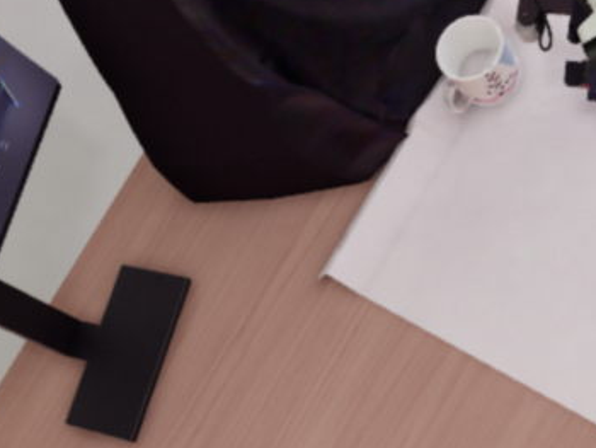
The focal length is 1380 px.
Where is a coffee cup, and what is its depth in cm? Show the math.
Pixel: (506, 77)
Edges: (467, 15), (486, 105)
Size in the image = √((486 − 467)² + (105 − 15)²) = 92 px
Physical size ≈ 10.8 cm
Distance = focal length × physical size ÷ size in the image = 1380 × 10.8 ÷ 92 = 162.0 cm
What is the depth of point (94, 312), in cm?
181.8
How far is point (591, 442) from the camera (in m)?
1.517
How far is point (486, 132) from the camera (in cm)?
167.7
